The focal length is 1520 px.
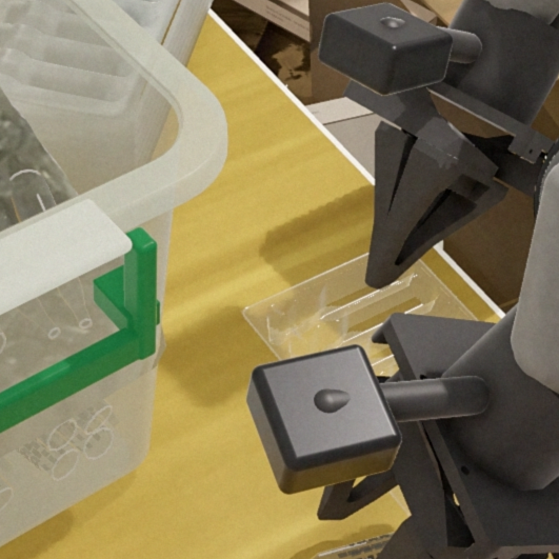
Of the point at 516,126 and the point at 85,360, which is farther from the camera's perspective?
the point at 516,126

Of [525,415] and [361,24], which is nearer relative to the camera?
[525,415]

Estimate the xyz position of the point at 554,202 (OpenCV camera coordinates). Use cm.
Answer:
(9.1, -2.6, 50.6)

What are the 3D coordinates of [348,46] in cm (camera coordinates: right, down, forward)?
(2.9, -9.8, 64.0)

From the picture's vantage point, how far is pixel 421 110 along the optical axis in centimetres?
70.5

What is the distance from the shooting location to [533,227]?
4.234 ft

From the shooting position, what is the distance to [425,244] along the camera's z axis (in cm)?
73.9

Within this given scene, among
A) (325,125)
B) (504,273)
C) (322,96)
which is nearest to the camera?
(325,125)

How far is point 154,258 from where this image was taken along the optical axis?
50.7cm

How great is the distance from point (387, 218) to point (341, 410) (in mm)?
222

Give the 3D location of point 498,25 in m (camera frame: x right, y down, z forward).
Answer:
(0.100, -0.115, 0.693)

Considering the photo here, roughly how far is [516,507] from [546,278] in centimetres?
9.1

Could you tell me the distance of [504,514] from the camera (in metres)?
0.543

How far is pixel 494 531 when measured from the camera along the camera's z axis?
53.4 centimetres

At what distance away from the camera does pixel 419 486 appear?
0.559m

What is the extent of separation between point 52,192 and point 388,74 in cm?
14.7

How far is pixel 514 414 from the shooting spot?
536mm

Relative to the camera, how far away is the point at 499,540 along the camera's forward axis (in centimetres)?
53.2

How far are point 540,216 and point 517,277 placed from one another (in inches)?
34.08

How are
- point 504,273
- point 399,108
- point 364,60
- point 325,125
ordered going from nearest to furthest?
1. point 364,60
2. point 399,108
3. point 325,125
4. point 504,273

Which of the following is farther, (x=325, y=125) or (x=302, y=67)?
(x=302, y=67)

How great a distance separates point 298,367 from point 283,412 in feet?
0.061

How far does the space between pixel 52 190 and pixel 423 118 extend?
18.1 centimetres
